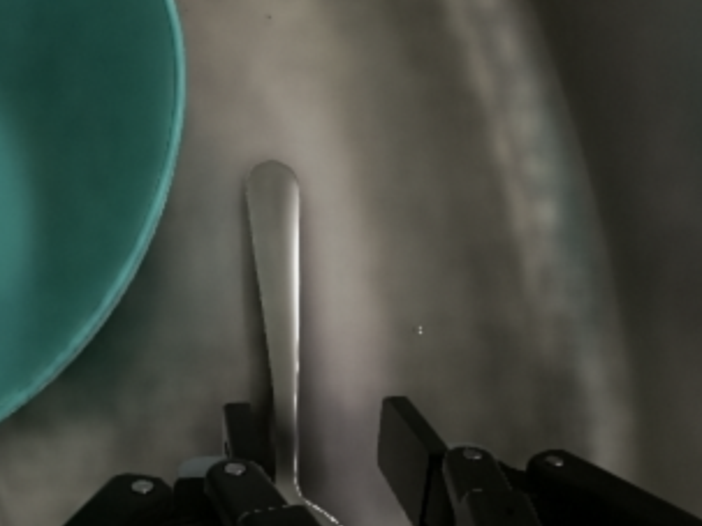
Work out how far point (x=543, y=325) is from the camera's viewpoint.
Around 215mm.

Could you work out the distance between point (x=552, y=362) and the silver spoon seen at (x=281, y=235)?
Around 106mm.

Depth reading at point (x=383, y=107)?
Around 219mm.

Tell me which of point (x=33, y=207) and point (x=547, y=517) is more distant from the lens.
Point (x=33, y=207).

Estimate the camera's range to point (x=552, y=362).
Around 212mm.

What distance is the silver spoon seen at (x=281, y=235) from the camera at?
Around 195mm.

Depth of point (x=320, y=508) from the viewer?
Around 178mm.

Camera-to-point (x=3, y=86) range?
Around 179mm.

